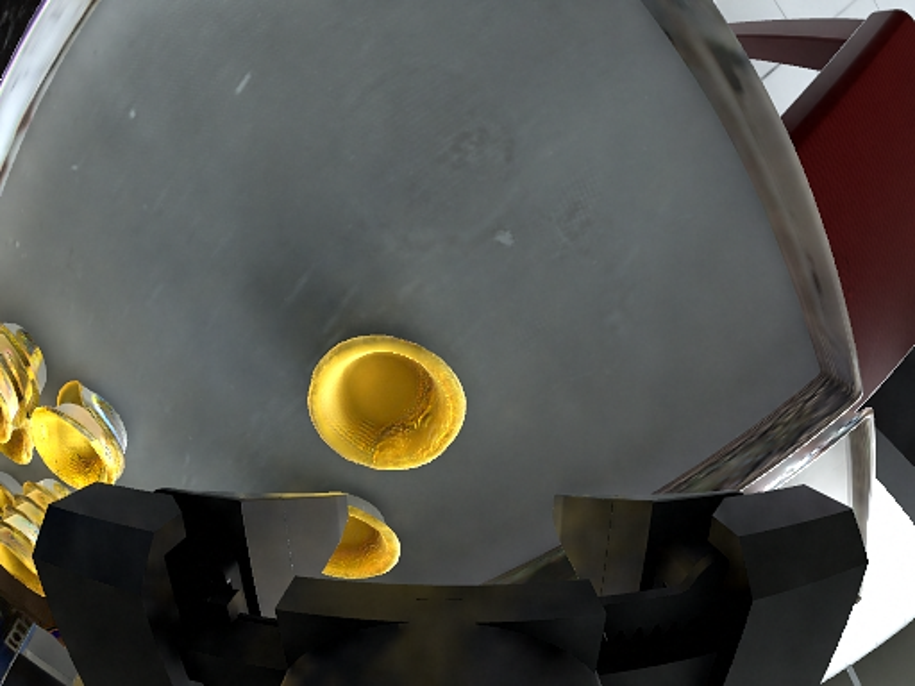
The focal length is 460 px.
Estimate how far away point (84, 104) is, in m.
0.140
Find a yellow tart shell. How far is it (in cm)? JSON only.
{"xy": [395, 379], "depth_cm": 19.7}
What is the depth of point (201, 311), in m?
0.186
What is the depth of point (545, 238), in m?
0.173
